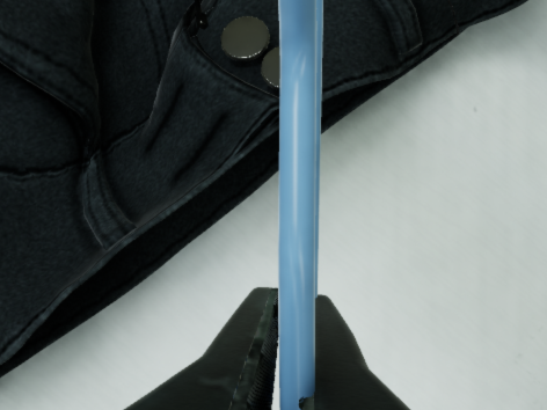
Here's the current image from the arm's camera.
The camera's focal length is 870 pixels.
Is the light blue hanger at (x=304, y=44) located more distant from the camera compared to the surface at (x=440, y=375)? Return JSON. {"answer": false}
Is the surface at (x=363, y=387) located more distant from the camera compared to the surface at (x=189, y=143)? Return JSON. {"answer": false}
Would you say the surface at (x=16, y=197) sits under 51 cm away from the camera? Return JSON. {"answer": true}
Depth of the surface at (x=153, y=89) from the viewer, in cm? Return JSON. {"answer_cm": 35.0}
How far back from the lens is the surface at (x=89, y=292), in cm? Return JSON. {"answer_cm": 33.7}
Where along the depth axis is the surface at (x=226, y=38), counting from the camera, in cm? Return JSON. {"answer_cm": 31.3}
